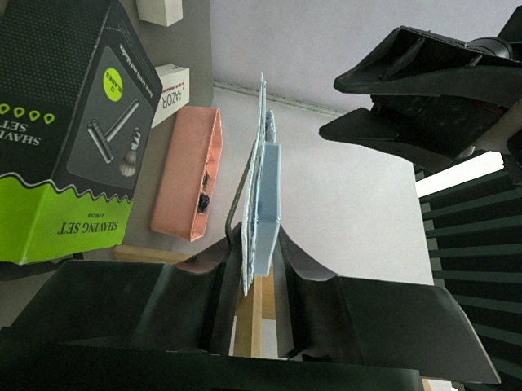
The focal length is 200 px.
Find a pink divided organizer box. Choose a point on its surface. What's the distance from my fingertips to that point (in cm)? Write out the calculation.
Where the fingertips would meet: at (260, 221), depth: about 14.4 cm
Pink divided organizer box: at (171, 208), depth: about 39.8 cm
Forward = object depth - fingertip depth = 39.8 - 14.4 = 25.4 cm
Right of the fingertips: about -18.0 cm
Down from the fingertips: about 0.7 cm
Distance = sqrt(forward^2 + right^2 + down^2) = sqrt(25.4^2 + (-18.0)^2 + 0.7^2) = 31.1 cm
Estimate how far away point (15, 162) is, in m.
0.109
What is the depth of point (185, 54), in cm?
42.4
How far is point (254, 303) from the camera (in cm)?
26.9
